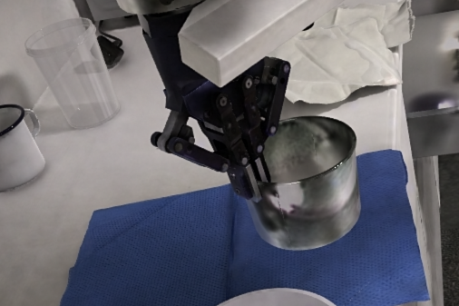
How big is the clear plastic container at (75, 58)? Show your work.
Real size ≈ 15.6 cm
Edge pixels: (55, 22), (89, 127)
Size in pixels = √((89 - 55)² + (127 - 22)²) = 110 px
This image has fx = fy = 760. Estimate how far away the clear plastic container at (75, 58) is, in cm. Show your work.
Depth = focal length × real size / size in pixels = 760 × 15.6 / 110 = 107.8 cm
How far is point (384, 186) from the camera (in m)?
0.822
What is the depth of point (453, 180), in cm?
230.7
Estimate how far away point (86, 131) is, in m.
1.091
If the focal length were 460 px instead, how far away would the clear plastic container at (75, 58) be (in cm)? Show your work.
Depth = focal length × real size / size in pixels = 460 × 15.6 / 110 = 65.2 cm
